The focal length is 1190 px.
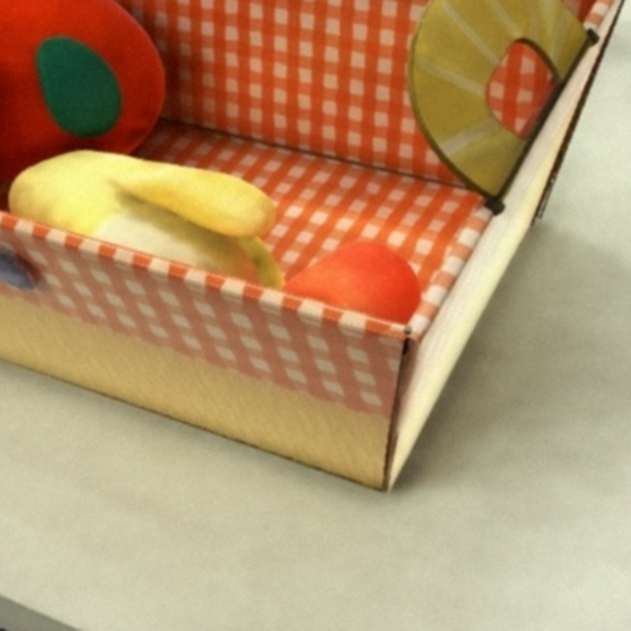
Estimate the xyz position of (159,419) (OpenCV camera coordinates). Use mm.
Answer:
(-51, 34, 390)

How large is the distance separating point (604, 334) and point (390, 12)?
13.4 centimetres

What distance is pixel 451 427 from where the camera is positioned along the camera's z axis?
1.237 ft

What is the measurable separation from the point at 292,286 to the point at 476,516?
8.7 cm

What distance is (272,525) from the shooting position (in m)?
0.358

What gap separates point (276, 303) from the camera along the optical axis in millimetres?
283

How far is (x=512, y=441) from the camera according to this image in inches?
14.61

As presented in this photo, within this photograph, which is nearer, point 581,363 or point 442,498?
point 442,498

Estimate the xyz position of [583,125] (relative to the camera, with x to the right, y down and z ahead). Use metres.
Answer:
(0.105, -0.074, 0.473)

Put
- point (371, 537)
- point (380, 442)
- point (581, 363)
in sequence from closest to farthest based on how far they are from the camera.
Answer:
point (380, 442) < point (371, 537) < point (581, 363)

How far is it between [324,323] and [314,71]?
0.189 m

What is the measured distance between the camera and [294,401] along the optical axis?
0.330 meters

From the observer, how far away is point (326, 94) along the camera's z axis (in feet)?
1.466

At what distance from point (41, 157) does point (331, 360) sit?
0.177 meters

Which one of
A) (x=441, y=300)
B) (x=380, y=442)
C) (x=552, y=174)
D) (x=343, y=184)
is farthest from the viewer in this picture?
(x=343, y=184)

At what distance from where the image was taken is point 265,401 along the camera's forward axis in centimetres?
34.0

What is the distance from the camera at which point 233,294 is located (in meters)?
0.287

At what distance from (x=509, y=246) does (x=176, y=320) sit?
0.135 metres

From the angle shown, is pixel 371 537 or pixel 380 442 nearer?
pixel 380 442

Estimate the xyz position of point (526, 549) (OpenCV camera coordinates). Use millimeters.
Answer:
(60, 67, 344)

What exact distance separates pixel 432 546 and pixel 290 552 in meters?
0.042

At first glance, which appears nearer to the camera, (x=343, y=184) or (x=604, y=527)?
(x=604, y=527)

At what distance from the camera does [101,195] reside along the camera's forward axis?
14.68 inches
